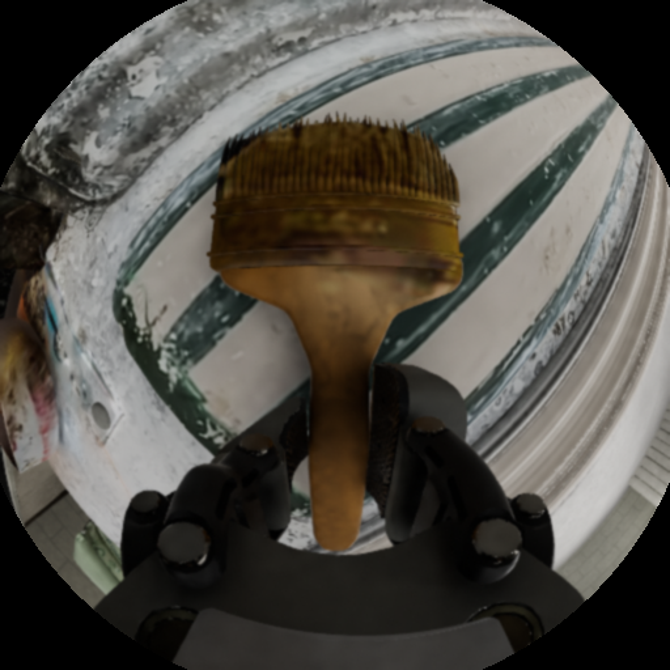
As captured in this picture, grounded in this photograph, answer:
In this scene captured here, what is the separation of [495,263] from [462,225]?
1.09 inches

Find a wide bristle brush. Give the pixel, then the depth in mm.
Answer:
[347,250], 86 mm

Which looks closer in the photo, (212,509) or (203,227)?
(212,509)

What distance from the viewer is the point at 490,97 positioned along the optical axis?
0.329ft

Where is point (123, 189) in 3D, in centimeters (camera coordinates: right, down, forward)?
(-16.5, -11.4, 12.4)

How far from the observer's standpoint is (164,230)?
11.2 centimetres

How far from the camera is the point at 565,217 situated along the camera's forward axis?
0.113 metres

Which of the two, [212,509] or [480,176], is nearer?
[212,509]

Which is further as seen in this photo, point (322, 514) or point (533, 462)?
point (533, 462)

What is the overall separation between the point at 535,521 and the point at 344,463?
76 millimetres

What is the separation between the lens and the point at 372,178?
0.081 m

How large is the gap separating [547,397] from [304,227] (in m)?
0.192

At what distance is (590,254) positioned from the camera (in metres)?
0.119

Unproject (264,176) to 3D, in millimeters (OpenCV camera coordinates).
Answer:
(-27, -62, 82)

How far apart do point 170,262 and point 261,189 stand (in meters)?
0.070

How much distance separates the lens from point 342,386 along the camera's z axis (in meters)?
0.092

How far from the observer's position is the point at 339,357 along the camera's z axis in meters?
0.091

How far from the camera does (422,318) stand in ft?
0.384
